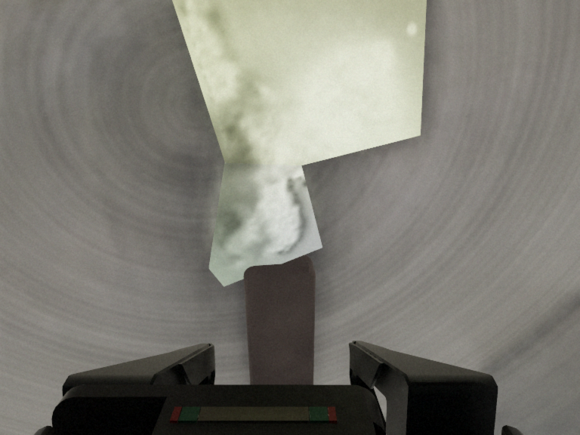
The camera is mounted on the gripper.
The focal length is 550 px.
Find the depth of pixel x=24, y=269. 7.4 inches
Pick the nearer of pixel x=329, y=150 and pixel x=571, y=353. pixel x=329, y=150
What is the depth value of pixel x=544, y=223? 8.0 inches
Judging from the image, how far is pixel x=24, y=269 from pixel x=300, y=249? 3.7 inches
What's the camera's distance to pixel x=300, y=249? 7.4 inches
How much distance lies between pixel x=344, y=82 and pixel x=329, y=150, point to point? 0.8 inches
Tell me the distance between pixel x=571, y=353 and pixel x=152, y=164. 7.1 inches
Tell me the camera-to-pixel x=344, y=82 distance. 6.3 inches
